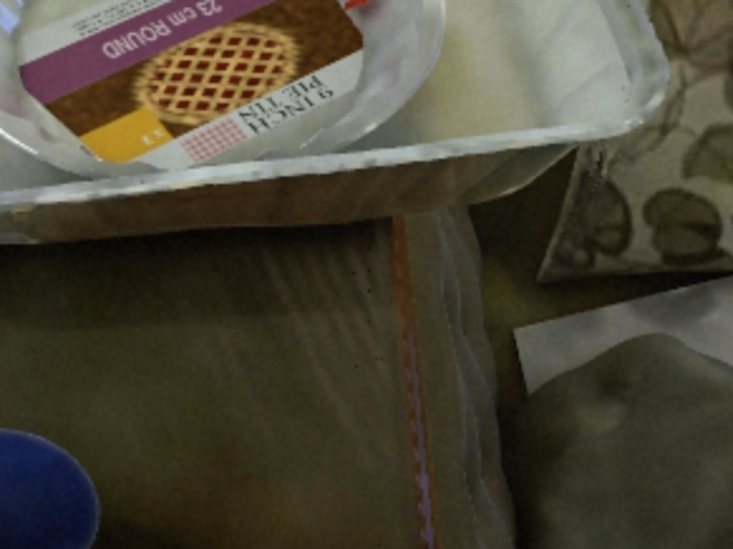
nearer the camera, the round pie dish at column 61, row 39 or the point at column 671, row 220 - The round pie dish at column 61, row 39
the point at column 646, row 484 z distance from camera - 1124 millimeters
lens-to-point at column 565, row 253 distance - 1301 millimeters
